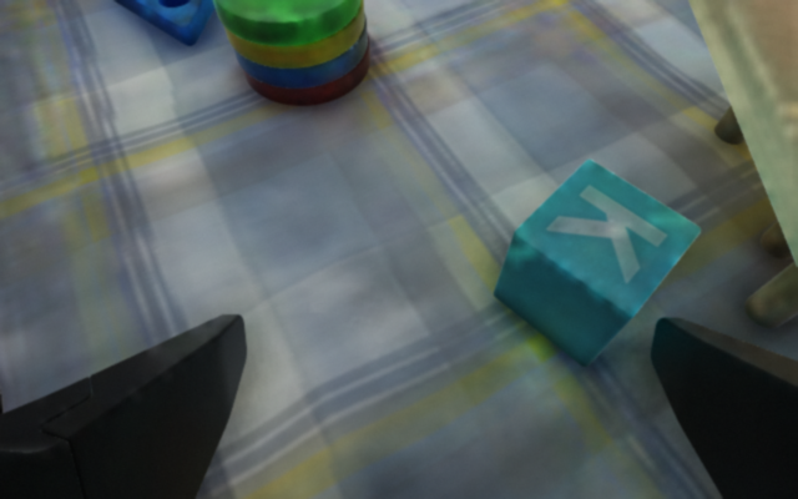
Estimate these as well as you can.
Side to side, the width of the blue block at <592, 280> is about 0.028 metres.
The estimate for the length of the blue block at <592, 280> is 0.040 metres.
Judging by eye, the red ring at <283, 95> is 0.170 metres from the camera.
